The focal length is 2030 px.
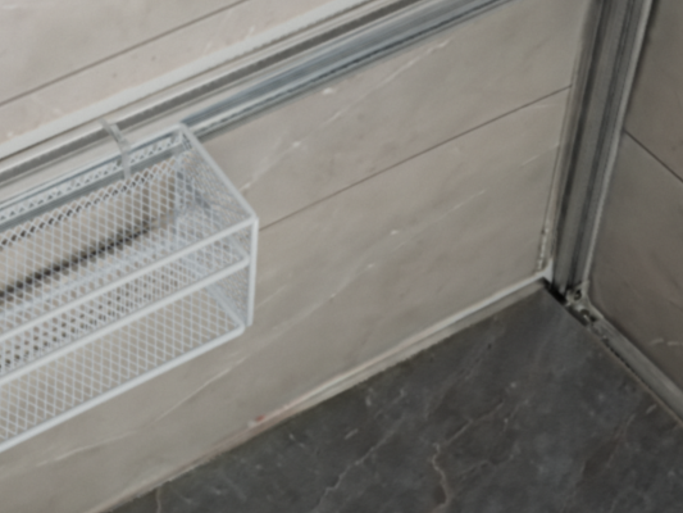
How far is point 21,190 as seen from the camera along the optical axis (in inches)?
53.23

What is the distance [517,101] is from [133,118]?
426mm

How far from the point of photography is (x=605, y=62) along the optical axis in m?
1.708

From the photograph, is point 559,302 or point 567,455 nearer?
point 567,455

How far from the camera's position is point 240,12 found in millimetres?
1426

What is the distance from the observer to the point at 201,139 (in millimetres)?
1431

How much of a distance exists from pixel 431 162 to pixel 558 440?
0.274 metres

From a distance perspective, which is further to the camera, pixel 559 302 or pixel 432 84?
pixel 559 302

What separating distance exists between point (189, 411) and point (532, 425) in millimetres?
306

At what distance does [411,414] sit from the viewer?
1.789 meters

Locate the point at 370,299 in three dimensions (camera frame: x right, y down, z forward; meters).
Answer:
(0.026, 0.038, 1.783)

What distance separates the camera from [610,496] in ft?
5.710

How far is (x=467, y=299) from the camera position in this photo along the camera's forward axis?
6.144ft

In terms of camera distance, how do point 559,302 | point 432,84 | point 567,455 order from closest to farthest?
point 432,84 < point 567,455 < point 559,302

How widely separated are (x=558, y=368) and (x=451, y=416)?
114 millimetres

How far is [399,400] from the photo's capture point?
5.900 feet

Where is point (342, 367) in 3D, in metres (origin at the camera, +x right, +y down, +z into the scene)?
(0.001, 0.099, 1.815)

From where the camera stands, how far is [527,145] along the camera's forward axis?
177.5 cm

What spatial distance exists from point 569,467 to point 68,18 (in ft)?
2.191

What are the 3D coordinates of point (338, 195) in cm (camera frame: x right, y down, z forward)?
(-0.2, -5.0, 165.7)

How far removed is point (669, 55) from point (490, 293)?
31.2cm

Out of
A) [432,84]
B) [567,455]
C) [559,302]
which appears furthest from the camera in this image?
[559,302]
